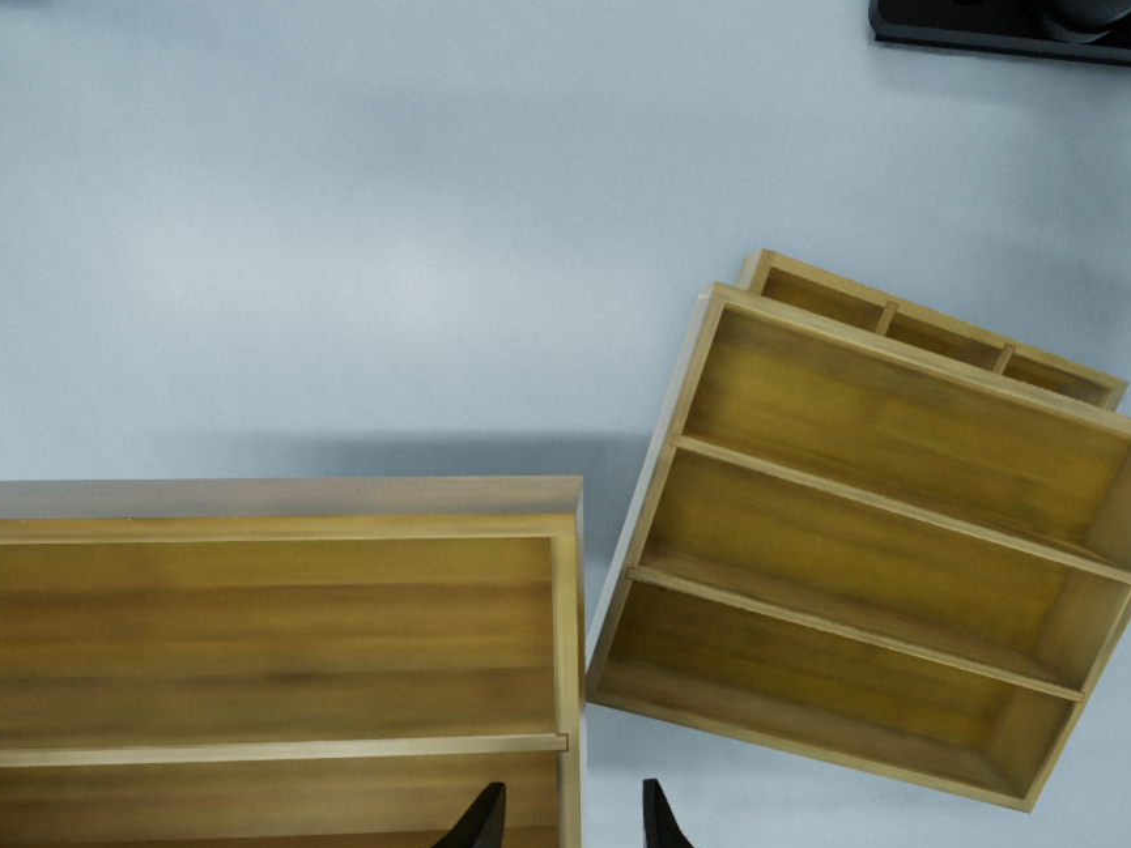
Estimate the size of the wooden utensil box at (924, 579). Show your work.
True size ≈ 25.7 cm
Edges: (637, 486), (1117, 642)
Apparent size = √((1117 - 637)² + (642 - 486)²) = 505 px
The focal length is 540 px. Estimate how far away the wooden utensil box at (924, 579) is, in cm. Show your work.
Distance from the camera = focal length × true size / apparent size = 540 × 25.7 / 505 = 27.5 cm
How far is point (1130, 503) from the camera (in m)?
0.281
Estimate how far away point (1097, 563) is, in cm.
26.5
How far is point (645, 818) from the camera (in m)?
0.149
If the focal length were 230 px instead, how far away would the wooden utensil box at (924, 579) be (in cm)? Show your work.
Distance from the camera = focal length × true size / apparent size = 230 × 25.7 / 505 = 11.7 cm
